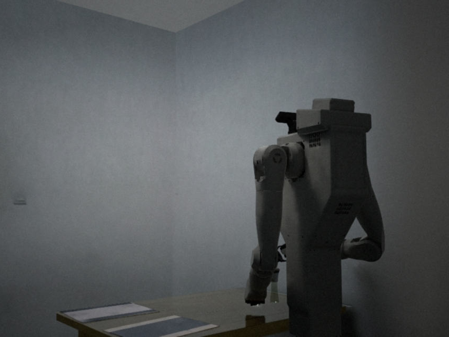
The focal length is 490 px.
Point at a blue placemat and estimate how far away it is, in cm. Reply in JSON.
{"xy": [172, 325], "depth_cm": 223.9}
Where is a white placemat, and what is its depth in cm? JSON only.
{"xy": [119, 308], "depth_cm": 259.4}
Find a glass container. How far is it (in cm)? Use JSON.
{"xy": [273, 283], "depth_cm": 273.0}
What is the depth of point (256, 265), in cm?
209.5
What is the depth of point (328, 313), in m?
2.07
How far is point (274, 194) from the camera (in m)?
2.04
